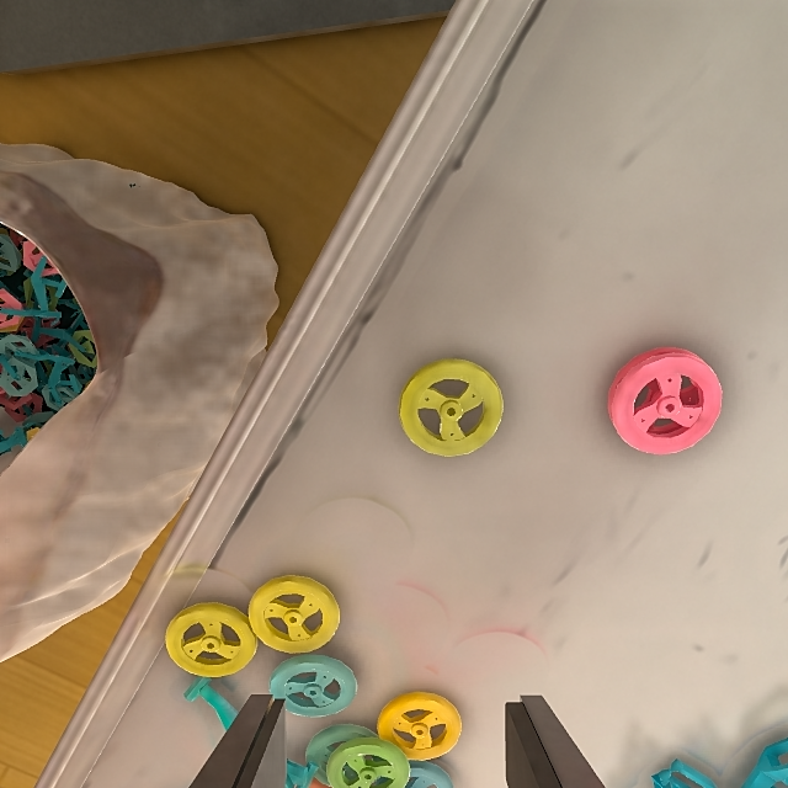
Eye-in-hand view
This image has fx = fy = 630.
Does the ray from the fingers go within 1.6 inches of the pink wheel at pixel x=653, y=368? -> no
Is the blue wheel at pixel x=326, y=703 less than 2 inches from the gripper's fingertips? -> no
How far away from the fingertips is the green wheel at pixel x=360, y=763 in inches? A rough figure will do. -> about 5 inches
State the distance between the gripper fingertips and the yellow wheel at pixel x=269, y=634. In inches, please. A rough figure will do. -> about 4 inches
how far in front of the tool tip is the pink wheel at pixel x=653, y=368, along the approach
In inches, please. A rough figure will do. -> about 2 inches
